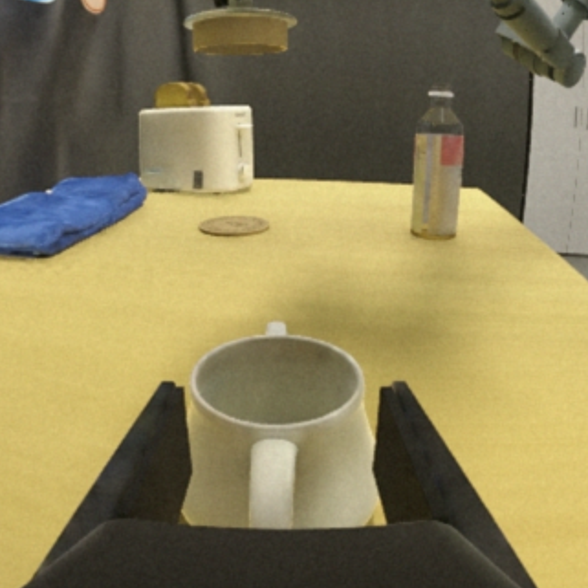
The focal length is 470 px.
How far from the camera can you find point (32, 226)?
508 mm

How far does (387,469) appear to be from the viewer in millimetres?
107

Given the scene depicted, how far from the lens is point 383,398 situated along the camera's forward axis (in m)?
0.114

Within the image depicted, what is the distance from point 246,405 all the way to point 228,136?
0.686 metres

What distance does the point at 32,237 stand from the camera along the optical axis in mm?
488

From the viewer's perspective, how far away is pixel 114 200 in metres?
0.663

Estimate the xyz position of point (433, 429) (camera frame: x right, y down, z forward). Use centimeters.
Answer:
(3.0, 3.0, 9.6)

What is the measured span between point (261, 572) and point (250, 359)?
177 mm

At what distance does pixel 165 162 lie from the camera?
2.806ft

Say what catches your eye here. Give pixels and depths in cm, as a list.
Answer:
- bottle (436, 191): 55.5 cm
- blue folded towel (33, 237): 48.8 cm
- white toaster (228, 141): 80.8 cm

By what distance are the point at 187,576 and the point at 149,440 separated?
8.1 cm

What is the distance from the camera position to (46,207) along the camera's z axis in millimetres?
610

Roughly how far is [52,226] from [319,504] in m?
0.494

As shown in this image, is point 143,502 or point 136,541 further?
point 143,502

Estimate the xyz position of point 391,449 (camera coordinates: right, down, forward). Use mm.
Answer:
(23, 37, 104)

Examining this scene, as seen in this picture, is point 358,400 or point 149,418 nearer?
point 149,418

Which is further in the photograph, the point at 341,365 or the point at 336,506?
the point at 341,365

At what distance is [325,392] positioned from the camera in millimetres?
203
